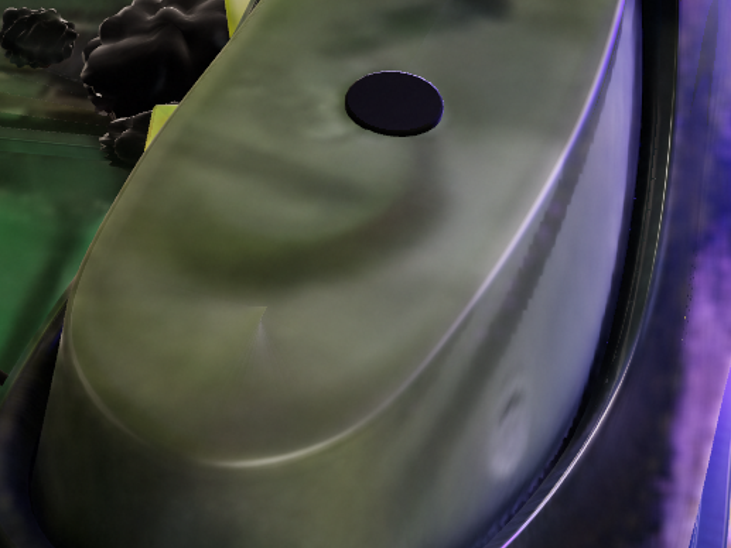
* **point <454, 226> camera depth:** 8.5 cm
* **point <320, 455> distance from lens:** 6.7 cm
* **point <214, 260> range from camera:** 7.9 cm
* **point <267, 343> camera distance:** 7.3 cm
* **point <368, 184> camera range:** 8.8 cm
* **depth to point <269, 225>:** 8.3 cm
